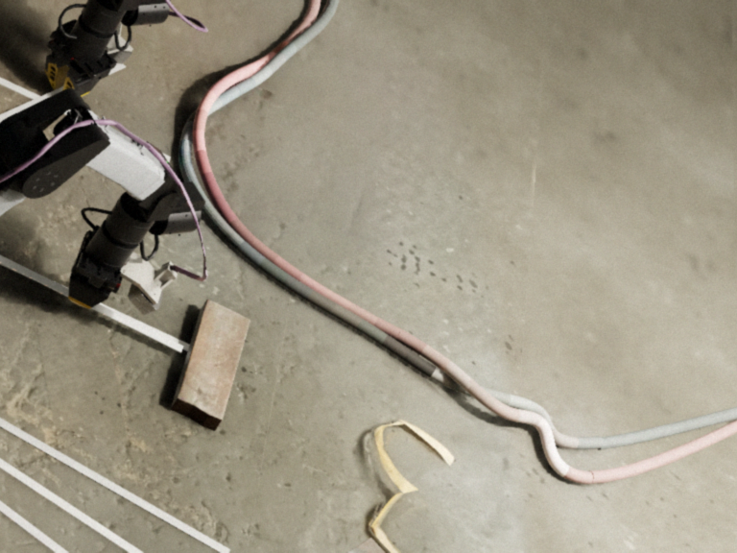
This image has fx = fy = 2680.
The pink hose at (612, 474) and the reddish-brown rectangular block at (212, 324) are 0.66 meters apart.
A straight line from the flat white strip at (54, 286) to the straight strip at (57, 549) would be 0.44 meters long.
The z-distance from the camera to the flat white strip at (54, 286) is 3.73 meters.
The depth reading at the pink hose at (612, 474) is 4.01 meters.
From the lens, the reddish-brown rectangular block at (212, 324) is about 3.82 meters away.
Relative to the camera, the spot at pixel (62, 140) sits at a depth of 3.36 meters.
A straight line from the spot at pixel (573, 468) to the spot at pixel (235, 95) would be 0.80 meters long.
